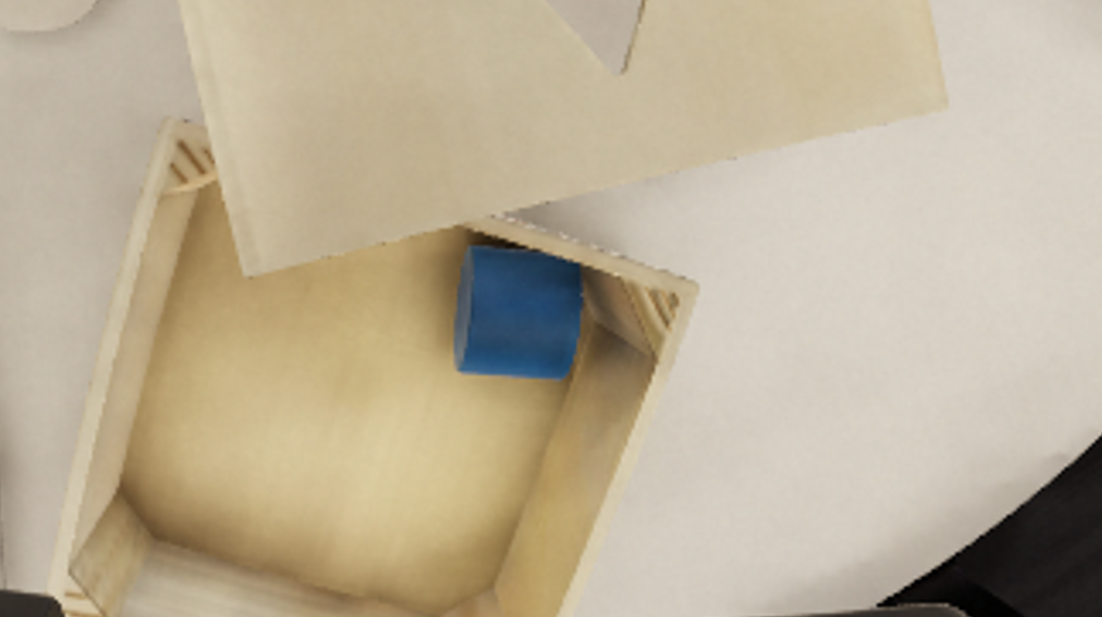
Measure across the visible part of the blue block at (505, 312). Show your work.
Real span ≈ 3.3 cm
Opposite edges: (457, 308), (579, 319)
Span in pixels = √((579 − 457)² + (319 − 308)²) = 122 px
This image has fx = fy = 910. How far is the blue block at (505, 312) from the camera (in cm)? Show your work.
Distance from the camera = focal length × real span / span in pixels = 910 × 3.3 / 122 = 24.6 cm
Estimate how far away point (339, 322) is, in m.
0.265
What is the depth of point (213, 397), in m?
0.265
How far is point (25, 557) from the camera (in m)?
0.271
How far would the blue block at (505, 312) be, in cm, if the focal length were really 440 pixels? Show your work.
Distance from the camera = focal length × real span / span in pixels = 440 × 3.3 / 122 = 11.9 cm
